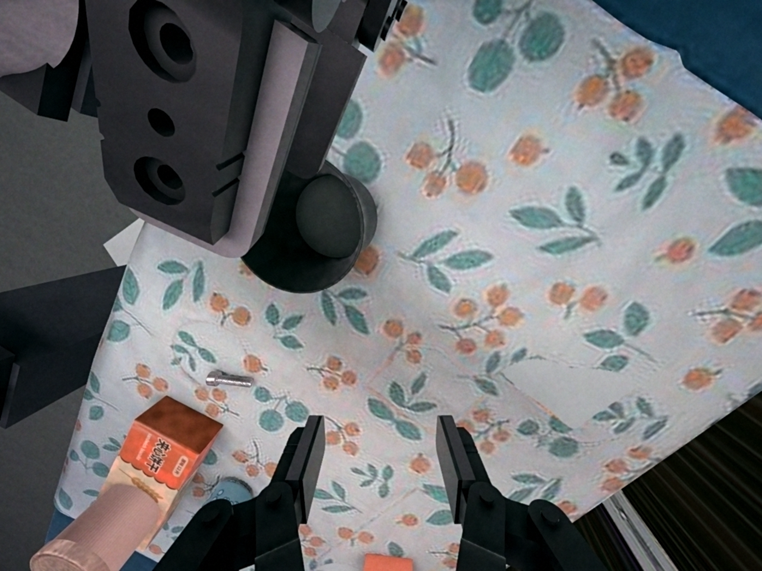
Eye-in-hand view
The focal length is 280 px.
In the left-right direction, the round container @ column 131, row 520 is displaced from the claw by 11.6 inches to the left.
Centering the tool tip on the spot at column 624, row 253 calls for a sideways translation of 8.5 inches to the right.
Measured at the fingertips, my distance to the small silver bolt is 10.6 inches.
Measured sideways from the fingers, the position of the spot at column 69, row 81 is 11.4 inches to the left.
Relative to the gripper, the spot at column 538, row 346 is on the right.
Measured in the wrist cam image, the round container @ column 131, row 520's vertical distance from the end effector's aim line is 9.6 inches down.
From the viewpoint of this photo, the spot at column 69, row 81 is 10.2 inches away.
